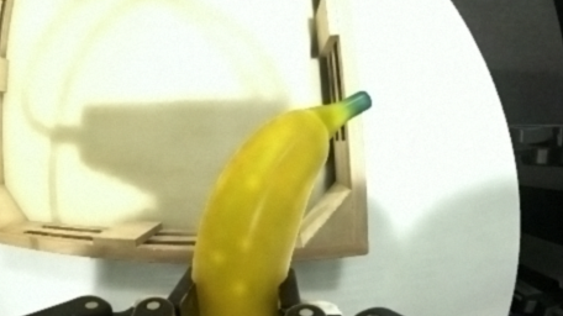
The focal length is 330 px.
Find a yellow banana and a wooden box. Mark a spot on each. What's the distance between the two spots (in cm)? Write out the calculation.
Yellow banana: pixel (231, 296), depth: about 9.8 cm
Wooden box: pixel (162, 66), depth: about 22.9 cm
Difference across the image: about 11.7 cm
Depth difference = 22.9 - 9.8 = 13.1 cm
Straight-line distance = sqrt(difference across the image^2 + depth difference^2) = sqrt(11.7^2 + 13.1^2) = 17.6 cm
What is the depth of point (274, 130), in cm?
11.6
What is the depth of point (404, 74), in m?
0.231
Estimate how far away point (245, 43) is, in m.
0.229
